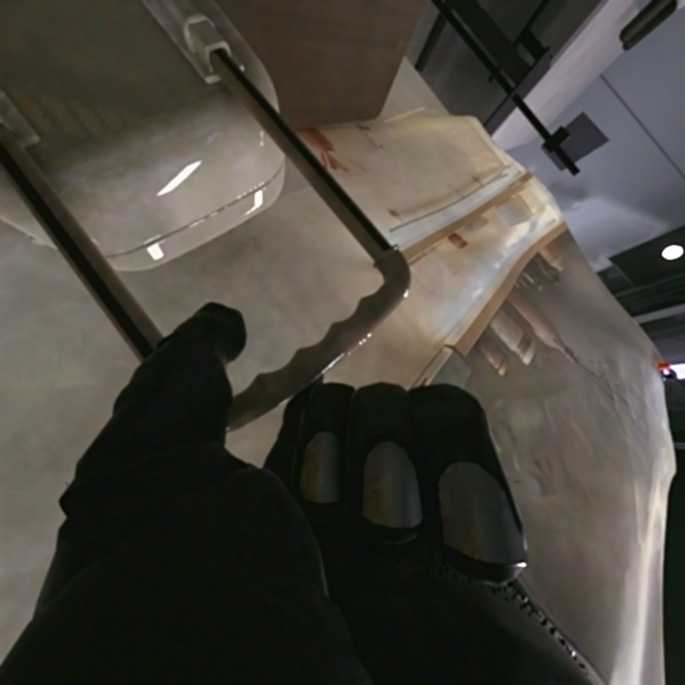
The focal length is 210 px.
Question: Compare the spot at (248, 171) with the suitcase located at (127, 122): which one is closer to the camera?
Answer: Looks like the suitcase located at (127, 122).

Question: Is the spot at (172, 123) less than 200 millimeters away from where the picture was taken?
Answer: Yes

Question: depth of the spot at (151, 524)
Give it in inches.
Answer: It's about 1.1 inches away.

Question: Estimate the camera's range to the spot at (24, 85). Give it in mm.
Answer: Approximately 107 millimeters.

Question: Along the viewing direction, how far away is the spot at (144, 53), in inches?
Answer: About 4.8 inches from the camera.

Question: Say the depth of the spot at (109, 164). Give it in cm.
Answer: It's roughly 11.2 centimeters from the lens.

